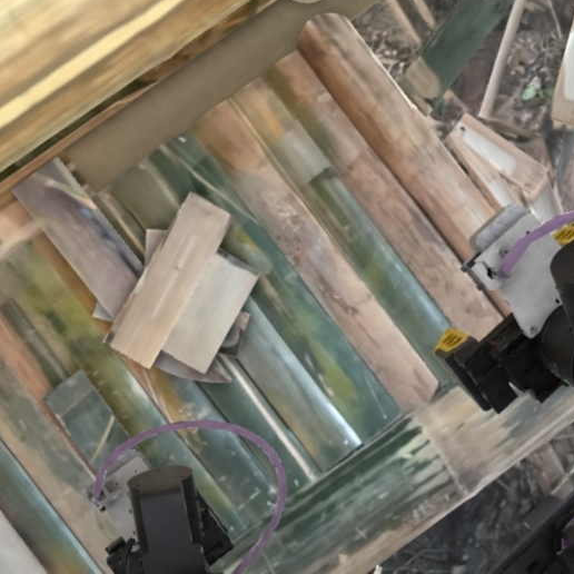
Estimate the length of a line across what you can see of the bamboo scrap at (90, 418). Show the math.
Physical size ~ 4.8 cm
Edge pixels: (69, 435), (108, 406)
Apparent size = sqrt((108 - 69)**2 + (435 - 406)**2) = 49 px
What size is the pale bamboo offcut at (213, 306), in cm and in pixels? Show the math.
Physical size ~ 11.9 cm
Edge pixels: (182, 362), (240, 260)
Apparent size = sqrt((240 - 182)**2 + (362 - 260)**2) = 117 px
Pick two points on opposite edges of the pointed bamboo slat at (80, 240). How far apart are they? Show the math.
Physical size ~ 5.6 cm
Edge pixels: (62, 255), (107, 220)
Apparent size = sqrt((107 - 62)**2 + (255 - 220)**2) = 57 px
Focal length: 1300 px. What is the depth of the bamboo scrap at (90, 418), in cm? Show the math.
Distance from the camera = focal length * physical size / apparent size = 1300 * 4.8 / 49 = 127.3 cm
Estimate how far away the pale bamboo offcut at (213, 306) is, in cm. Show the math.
Distance from the camera = focal length * physical size / apparent size = 1300 * 11.9 / 117 = 132.2 cm
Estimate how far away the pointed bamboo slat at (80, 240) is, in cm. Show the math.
Distance from the camera = focal length * physical size / apparent size = 1300 * 5.6 / 57 = 127.7 cm
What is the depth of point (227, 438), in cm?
132.7
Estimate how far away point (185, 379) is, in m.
1.32
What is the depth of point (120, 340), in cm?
126.5
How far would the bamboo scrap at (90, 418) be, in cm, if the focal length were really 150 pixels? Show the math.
Distance from the camera = focal length * physical size / apparent size = 150 * 4.8 / 49 = 14.7 cm
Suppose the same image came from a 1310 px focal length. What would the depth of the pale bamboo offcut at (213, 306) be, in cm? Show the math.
Distance from the camera = focal length * physical size / apparent size = 1310 * 11.9 / 117 = 133.2 cm
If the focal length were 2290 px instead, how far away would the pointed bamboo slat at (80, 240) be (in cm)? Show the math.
Distance from the camera = focal length * physical size / apparent size = 2290 * 5.6 / 57 = 225.0 cm
